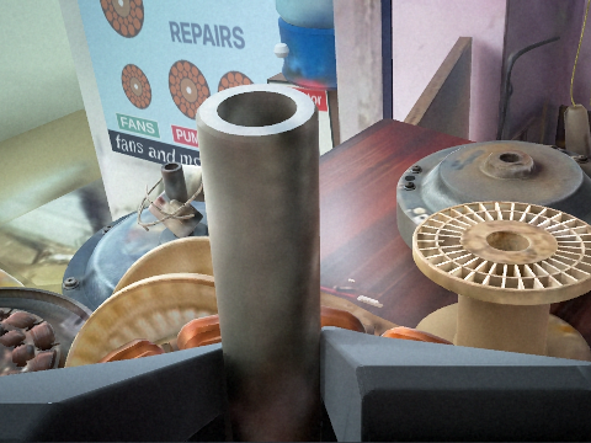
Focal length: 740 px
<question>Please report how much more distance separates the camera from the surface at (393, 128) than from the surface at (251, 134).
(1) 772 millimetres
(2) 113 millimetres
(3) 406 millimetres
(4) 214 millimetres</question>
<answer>(1) 772 millimetres</answer>
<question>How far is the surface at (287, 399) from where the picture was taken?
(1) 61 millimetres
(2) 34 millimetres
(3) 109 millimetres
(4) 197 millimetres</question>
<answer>(3) 109 millimetres</answer>
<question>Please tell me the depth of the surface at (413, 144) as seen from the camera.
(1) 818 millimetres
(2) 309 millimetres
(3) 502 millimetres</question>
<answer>(1) 818 millimetres</answer>
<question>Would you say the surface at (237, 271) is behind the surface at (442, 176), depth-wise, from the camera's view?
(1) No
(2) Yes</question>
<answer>(1) No</answer>
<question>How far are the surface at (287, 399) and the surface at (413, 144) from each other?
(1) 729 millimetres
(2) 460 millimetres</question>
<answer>(1) 729 millimetres</answer>
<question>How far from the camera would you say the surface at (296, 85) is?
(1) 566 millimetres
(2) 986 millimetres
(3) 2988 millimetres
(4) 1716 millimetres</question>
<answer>(4) 1716 millimetres</answer>
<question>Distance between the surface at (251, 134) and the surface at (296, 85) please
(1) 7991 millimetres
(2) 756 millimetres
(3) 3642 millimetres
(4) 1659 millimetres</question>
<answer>(4) 1659 millimetres</answer>
